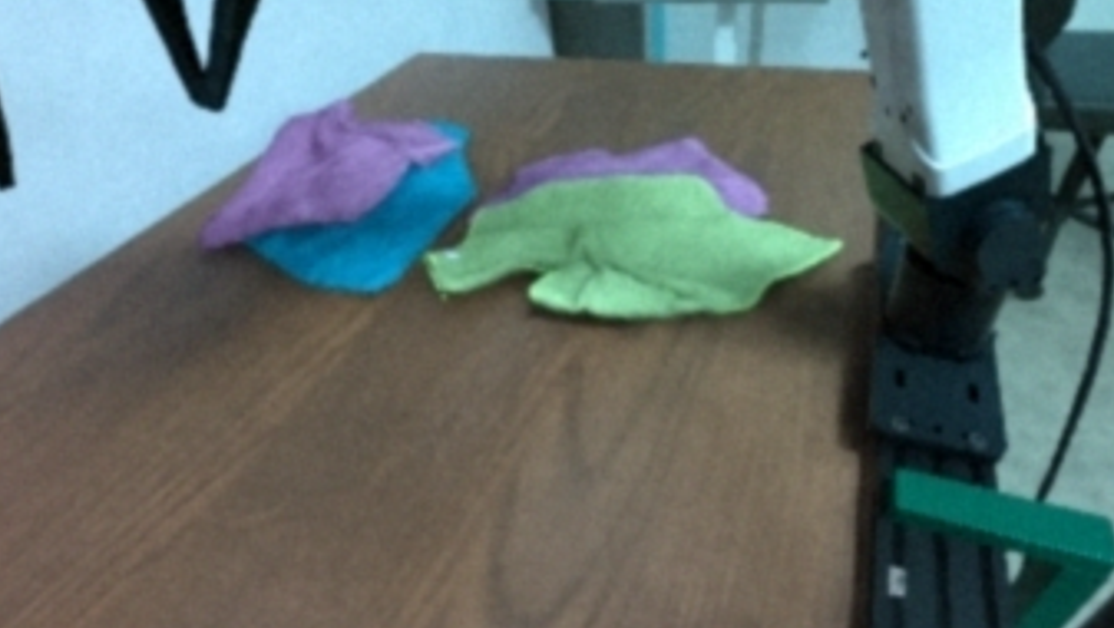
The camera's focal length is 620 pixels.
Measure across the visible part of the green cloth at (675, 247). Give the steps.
Actual span: about 34.3 cm
Endpoints: (460, 247), (838, 247)
Span in pixels = 838 - 460 = 378 px
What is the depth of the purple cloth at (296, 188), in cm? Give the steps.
Actual span: about 24.0 cm
Endpoints: (209, 251), (389, 122)
Span in pixels = sqrt((389 - 209)^2 + (251 - 122)^2) = 221 px
Depth = focal length * actual span / span in pixels = 620 * 24.0 / 221 = 67.3 cm
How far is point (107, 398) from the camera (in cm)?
48.0
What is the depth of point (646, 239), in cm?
55.8
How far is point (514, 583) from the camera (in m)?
0.34
